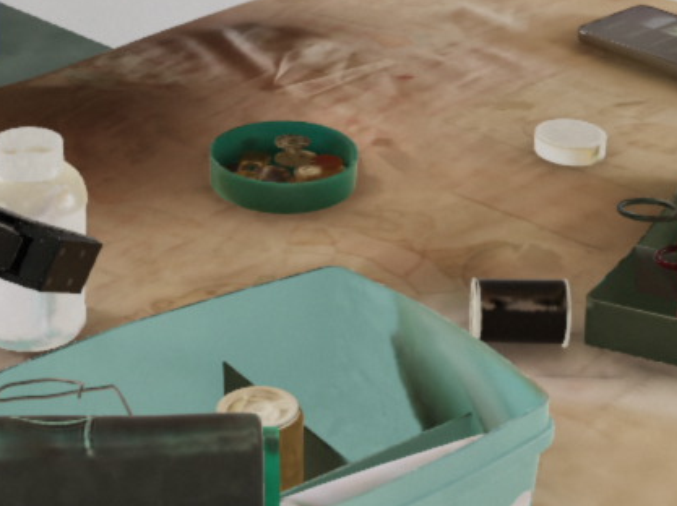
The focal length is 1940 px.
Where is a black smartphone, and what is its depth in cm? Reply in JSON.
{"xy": [635, 41], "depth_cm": 129.7}
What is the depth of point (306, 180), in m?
1.095
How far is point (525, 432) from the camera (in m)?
0.757
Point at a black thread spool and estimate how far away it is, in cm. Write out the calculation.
Position in the image: (526, 299)
Endpoints: (469, 311), (571, 313)
Size in pixels = sqrt((571 - 469)^2 + (313 - 311)^2) = 102 px
Actual size ≈ 5.1 cm
Depth = focal length * actual size / size in pixels = 1940 * 5.1 / 102 = 97.0 cm
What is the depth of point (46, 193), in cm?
90.0
